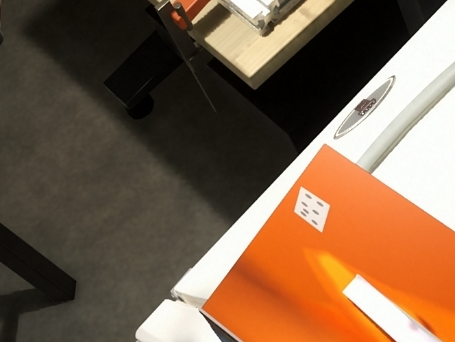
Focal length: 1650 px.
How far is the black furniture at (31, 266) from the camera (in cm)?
255.5
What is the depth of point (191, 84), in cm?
294.0
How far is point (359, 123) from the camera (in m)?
1.75
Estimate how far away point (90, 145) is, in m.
2.92
